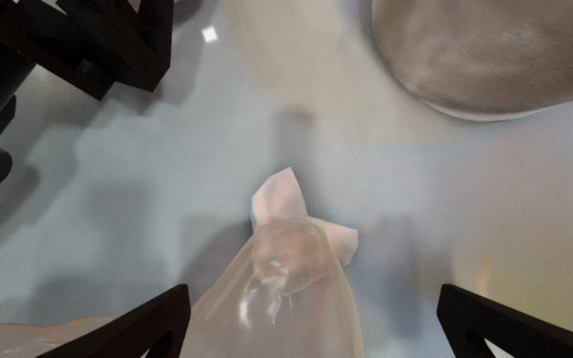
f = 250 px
[request] does the gripper need to shift left to line up with the spot at pixel (27, 4)
[reply] yes
[request] How far in the gripper's pointing direction does the spot at pixel (27, 4) lie beyond the fingertips? I need it in centimeters.
[reply] About 6 centimetres, forward only.
[request] How far past the fingertips, in the pointing direction, is the spot at pixel (447, 36)? I need it in centimeters.
[reply] The spot at pixel (447, 36): 6 centimetres.
[request] In the image from the wrist camera, what shift lines the gripper up on the spot at pixel (447, 36)? I need it in centimeters.
[reply] 7 centimetres right and 10 centimetres up in the gripper frame.
[request] Need to know: does aligning with the spot at pixel (164, 64) require a leftward move of the jaws?
[reply] yes
[request] How far must the jaws travel forward to reach the level of the spot at pixel (164, 64)? I need it in centimeters.
[reply] 7 centimetres forward.
